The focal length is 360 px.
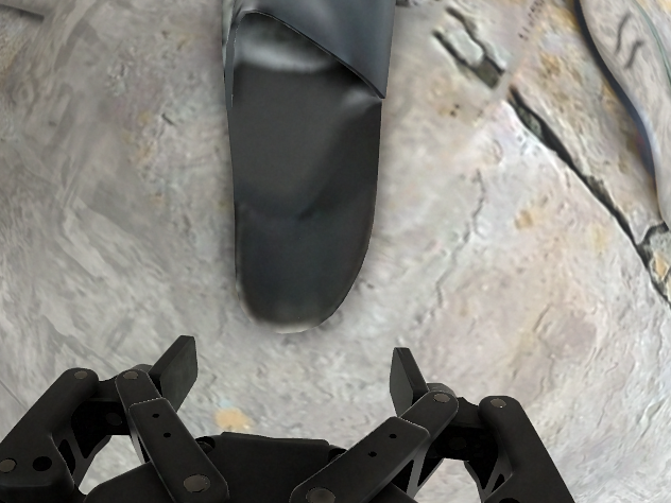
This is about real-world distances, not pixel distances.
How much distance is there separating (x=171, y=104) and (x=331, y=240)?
0.143 meters

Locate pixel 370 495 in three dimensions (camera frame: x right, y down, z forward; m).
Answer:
(0.007, 0.052, 0.065)

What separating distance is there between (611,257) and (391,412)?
8.80 inches

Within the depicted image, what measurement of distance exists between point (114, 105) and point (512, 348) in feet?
1.155

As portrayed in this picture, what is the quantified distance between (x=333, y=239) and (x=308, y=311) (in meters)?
0.048

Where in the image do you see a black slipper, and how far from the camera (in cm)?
[316, 136], 20.4 cm

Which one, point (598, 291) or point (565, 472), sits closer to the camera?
point (598, 291)

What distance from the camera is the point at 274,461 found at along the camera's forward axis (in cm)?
7.8

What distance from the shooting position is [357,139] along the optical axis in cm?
20.6

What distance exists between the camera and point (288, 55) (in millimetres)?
194

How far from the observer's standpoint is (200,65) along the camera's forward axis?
20.8 cm

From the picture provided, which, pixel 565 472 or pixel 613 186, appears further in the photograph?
pixel 565 472

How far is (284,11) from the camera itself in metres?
0.151

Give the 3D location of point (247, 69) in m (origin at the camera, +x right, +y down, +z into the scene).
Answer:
(-0.054, -0.110, 0.195)

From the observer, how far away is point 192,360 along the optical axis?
14.3cm

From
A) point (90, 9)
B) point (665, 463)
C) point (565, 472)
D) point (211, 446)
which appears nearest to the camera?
point (211, 446)

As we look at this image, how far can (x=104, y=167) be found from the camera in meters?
0.220

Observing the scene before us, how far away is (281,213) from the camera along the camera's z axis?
0.213 m
